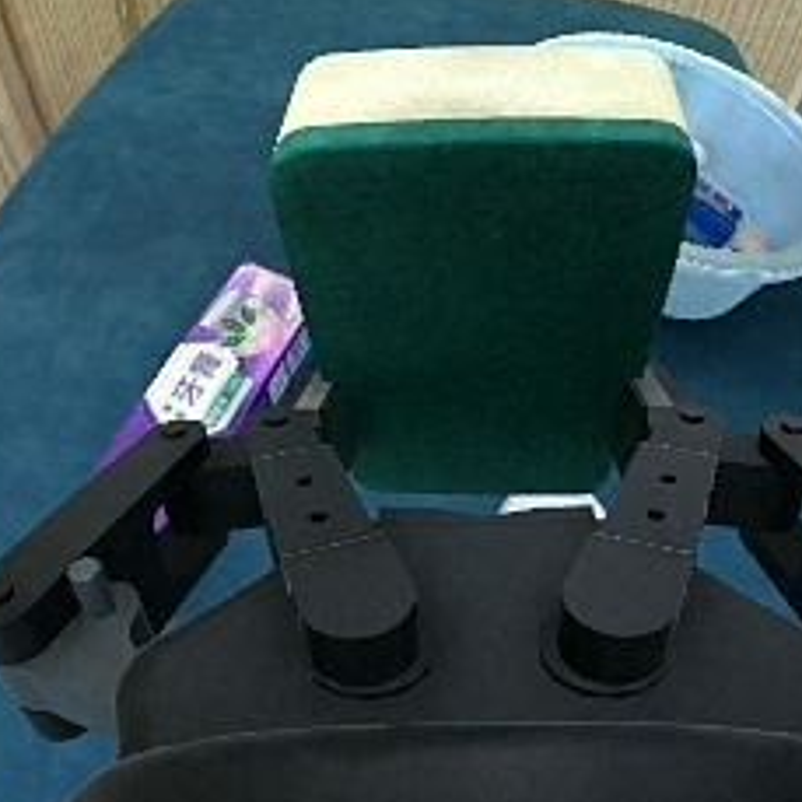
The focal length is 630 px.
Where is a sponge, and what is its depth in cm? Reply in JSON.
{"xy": [418, 218], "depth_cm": 9.6}
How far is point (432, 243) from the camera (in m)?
0.100
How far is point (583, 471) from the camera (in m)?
0.155
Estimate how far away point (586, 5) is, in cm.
69.7
